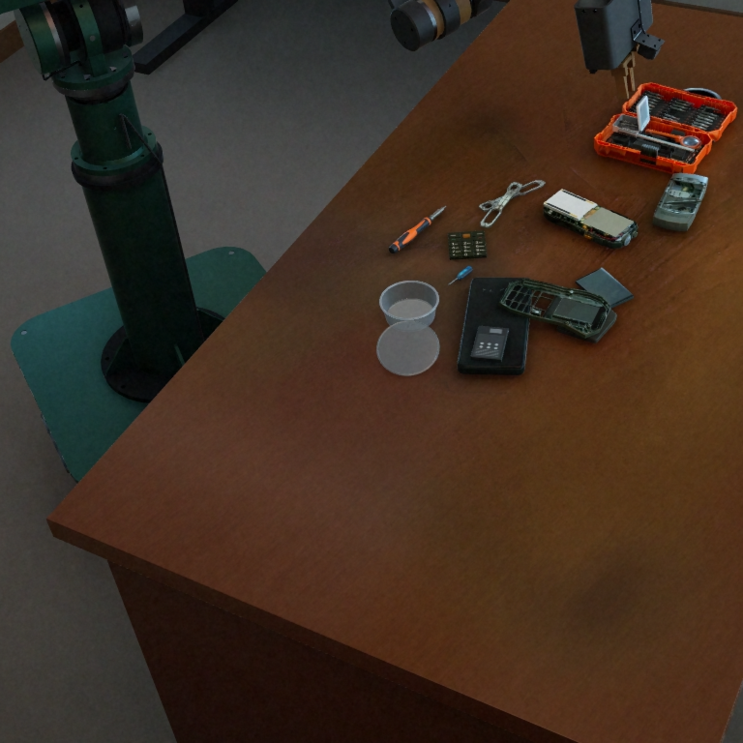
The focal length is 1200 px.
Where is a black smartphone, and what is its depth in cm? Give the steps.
Position in the image: (476, 307)
Edges: (463, 323), (529, 329)
Apparent span = sqrt((529 - 463)^2 + (329 - 323)^2) = 66 px
Actual span ≈ 7.7 cm
Depth = focal length * actual span / apparent span = 1200 * 7.7 / 66 = 140.0 cm
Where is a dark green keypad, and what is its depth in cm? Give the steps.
Position in the image: (473, 244)
Edges: (449, 246), (485, 244)
Apparent span = sqrt((485 - 449)^2 + (246 - 244)^2) = 36 px
Actual span ≈ 4.7 cm
Depth = focal length * actual span / apparent span = 1200 * 4.7 / 36 = 156.7 cm
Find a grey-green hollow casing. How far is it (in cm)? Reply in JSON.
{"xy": [677, 212], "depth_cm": 152.6}
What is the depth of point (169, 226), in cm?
197.2
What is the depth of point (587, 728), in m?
1.040
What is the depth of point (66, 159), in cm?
314.8
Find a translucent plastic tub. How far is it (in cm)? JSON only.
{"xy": [411, 322], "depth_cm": 140.1}
